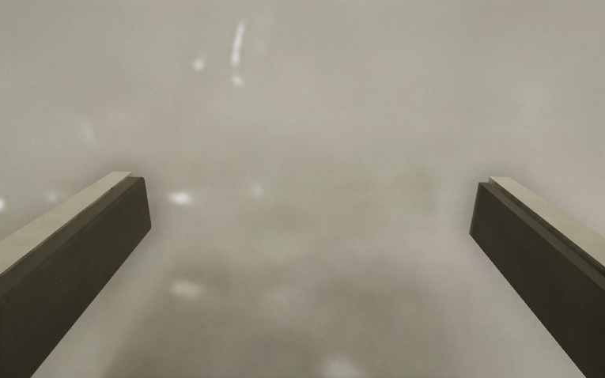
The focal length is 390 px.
(1) How far away from the viewer does the point at x=229, y=184 sit?
(A) 9.5 inches (B) 4.2 inches (C) 2.8 inches (D) 6.3 inches
Solution: B
(2) How far does the camera sit from the point at x=34, y=46?
(A) 2.2 inches (B) 4.4 inches
Solution: B
(3) What is the depth value of the point at x=135, y=106?
(A) 4.3 inches (B) 1.8 inches (C) 6.7 inches (D) 2.7 inches
Solution: A
(4) Does the camera see the point at x=14, y=326 at a greater distance than the point at x=407, y=89?
(A) No (B) Yes
Solution: A
(5) Could you work out the distance between the point at x=229, y=184 and the point at x=289, y=294?
(A) 2.0 inches (B) 1.3 inches
Solution: B
(6) Is the point at x=289, y=294 less than 5.4 inches from the camera?
(A) Yes (B) No
Solution: A
(7) What is the depth value of the point at x=205, y=137?
(A) 7.3 inches (B) 2.4 inches (C) 4.2 inches (D) 12.8 inches
Solution: C
